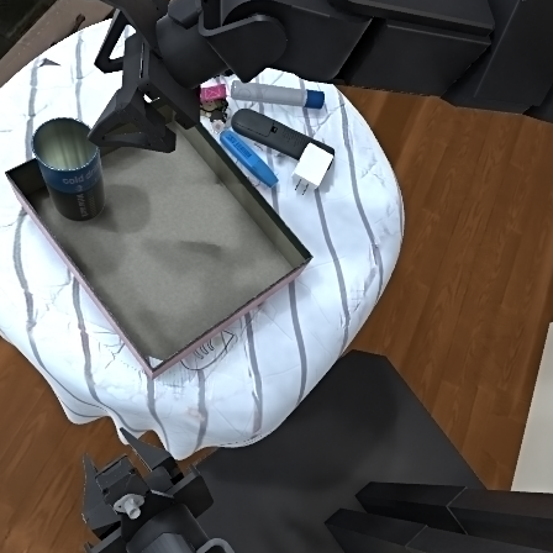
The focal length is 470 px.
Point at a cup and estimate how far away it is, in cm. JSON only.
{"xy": [63, 149], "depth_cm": 55.6}
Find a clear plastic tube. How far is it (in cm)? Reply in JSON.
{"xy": [251, 88], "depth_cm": 68.5}
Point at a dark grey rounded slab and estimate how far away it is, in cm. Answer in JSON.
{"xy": [278, 135], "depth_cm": 67.6}
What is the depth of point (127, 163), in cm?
63.8
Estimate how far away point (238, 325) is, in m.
0.601
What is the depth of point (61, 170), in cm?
49.1
